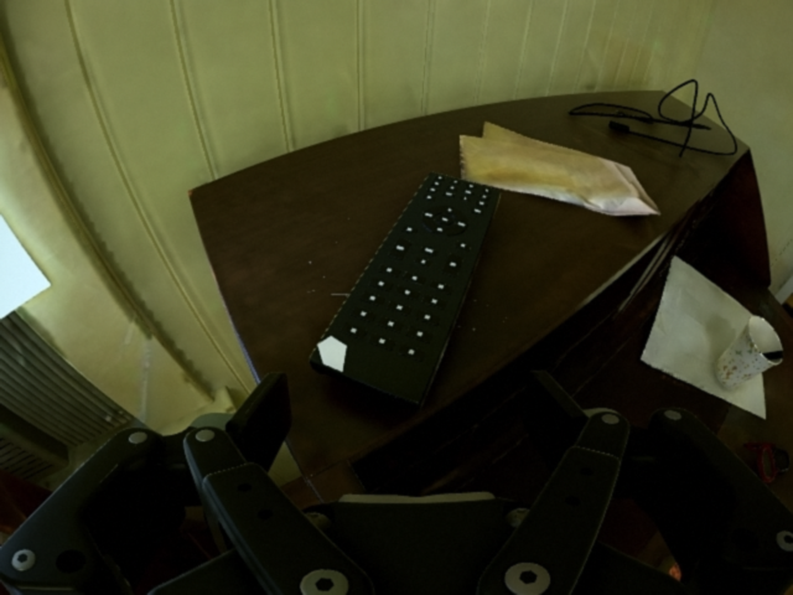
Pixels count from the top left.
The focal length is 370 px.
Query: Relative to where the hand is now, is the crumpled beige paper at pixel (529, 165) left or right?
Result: right
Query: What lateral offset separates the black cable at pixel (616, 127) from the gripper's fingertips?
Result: 0.280 m right
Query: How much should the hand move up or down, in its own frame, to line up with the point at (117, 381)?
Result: 0.117 m down
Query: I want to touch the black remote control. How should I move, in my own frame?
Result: 0.002 m left, 0.033 m up and 0.047 m forward
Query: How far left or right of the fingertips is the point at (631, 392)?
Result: 0.320 m right
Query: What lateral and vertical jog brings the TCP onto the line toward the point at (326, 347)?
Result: 0.033 m left and 0.009 m up
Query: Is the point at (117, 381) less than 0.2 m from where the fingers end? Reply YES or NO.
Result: NO
